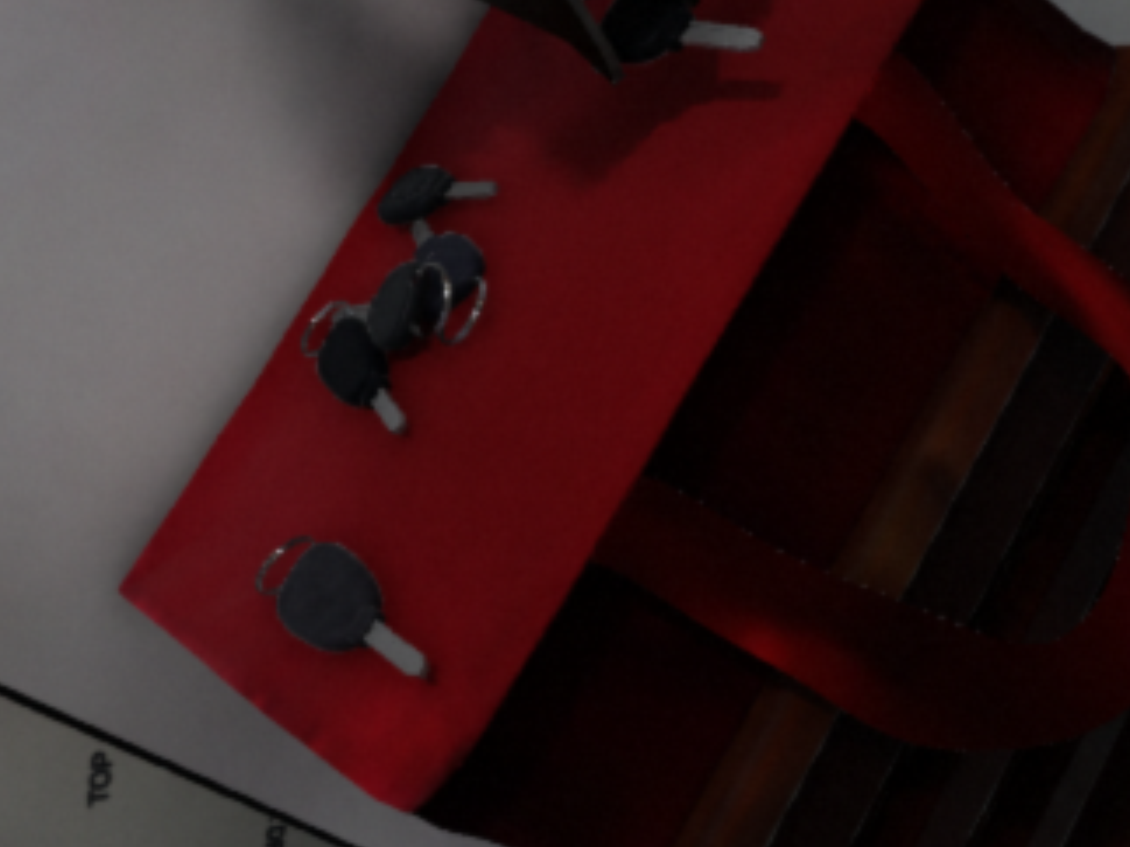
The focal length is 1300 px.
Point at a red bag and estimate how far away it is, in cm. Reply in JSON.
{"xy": [537, 533], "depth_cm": 35.0}
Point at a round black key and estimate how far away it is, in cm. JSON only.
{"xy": [386, 323], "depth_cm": 43.0}
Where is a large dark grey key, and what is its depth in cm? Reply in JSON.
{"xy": [337, 596], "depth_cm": 38.3}
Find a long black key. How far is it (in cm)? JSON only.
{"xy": [344, 348], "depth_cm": 44.7}
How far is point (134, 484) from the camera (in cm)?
48.3
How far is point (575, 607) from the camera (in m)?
0.360
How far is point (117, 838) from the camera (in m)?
0.519
